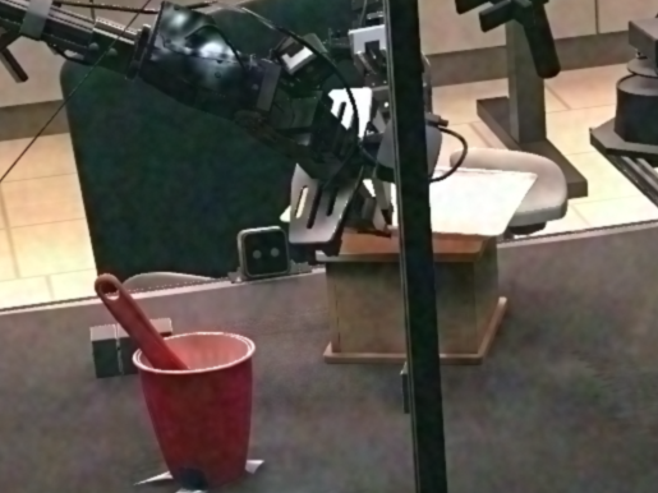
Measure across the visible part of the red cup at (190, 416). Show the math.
Physical size ~ 8.1 cm
Edges: (150, 419), (251, 413)
Apparent size = sqrt((251 - 150)**2 + (419 - 413)**2) = 101 px
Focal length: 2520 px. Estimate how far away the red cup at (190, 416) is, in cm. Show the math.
Distance = focal length * physical size / apparent size = 2520 * 8.1 / 101 = 202.1 cm
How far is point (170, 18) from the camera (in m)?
2.008
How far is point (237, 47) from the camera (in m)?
2.929
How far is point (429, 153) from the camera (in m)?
2.046
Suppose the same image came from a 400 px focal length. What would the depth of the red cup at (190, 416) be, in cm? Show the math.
Distance = focal length * physical size / apparent size = 400 * 8.1 / 101 = 32.1 cm
